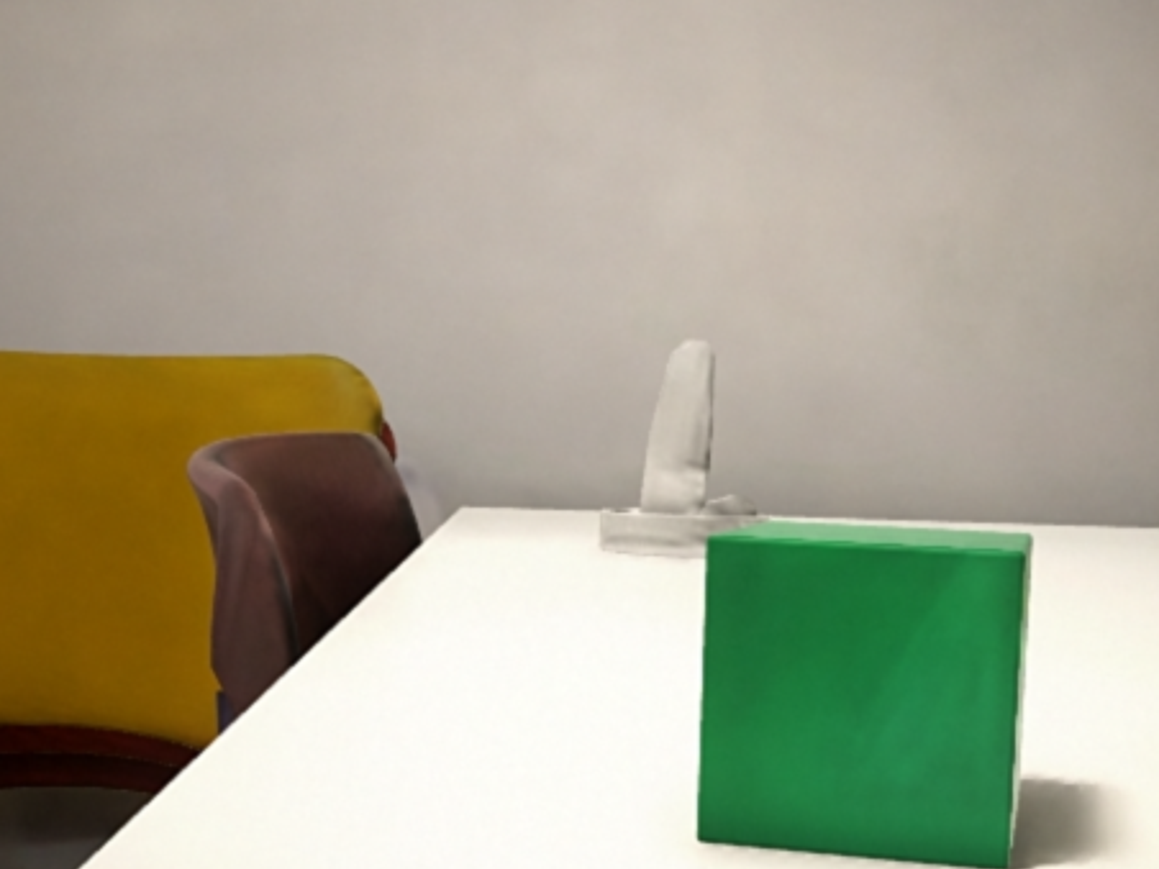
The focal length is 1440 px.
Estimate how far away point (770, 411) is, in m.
1.30
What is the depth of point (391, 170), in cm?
123.0
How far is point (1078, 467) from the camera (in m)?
1.36
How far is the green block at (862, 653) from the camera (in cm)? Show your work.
True size: about 5.5 cm
Opposite edges: (852, 855), (870, 525)
Size in pixels = sqrt((870 - 852)^2 + (855 - 525)^2) = 330 px
Depth = focal length * true size / size in pixels = 1440 * 5.5 / 330 = 24.0 cm
